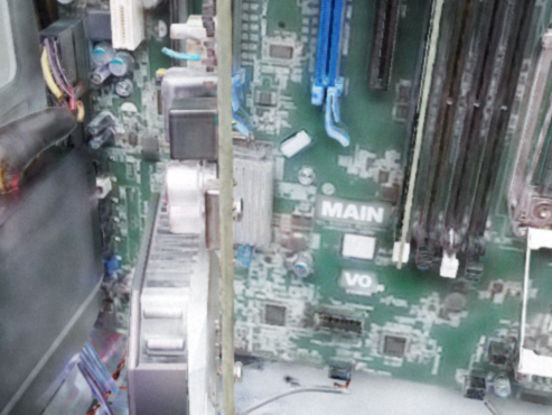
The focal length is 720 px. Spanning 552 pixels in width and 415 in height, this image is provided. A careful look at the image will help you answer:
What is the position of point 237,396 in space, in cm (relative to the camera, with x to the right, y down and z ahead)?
(-2.1, 10.4, 40.0)

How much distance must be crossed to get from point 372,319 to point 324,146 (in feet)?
0.303

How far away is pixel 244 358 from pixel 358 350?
61 mm

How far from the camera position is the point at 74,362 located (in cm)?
31.8

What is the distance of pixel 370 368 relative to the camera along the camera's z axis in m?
0.362

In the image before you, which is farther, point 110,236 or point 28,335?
point 110,236

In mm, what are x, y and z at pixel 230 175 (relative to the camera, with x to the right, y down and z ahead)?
(-6, -4, 89)

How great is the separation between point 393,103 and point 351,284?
0.301ft

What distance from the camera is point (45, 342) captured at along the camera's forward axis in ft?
0.918

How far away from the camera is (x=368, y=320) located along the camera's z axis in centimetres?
34.7

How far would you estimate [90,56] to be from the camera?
0.996ft

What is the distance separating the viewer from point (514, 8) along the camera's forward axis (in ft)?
0.870

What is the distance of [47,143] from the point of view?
0.262 m

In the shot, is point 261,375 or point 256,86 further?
point 261,375

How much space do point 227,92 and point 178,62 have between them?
0.686 ft

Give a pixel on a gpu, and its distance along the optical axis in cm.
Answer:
(185, 288), 11.0 cm

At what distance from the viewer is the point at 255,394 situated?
1.300ft

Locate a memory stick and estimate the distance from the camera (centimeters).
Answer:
(423, 99), 25.3 centimeters

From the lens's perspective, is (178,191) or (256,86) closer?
(178,191)
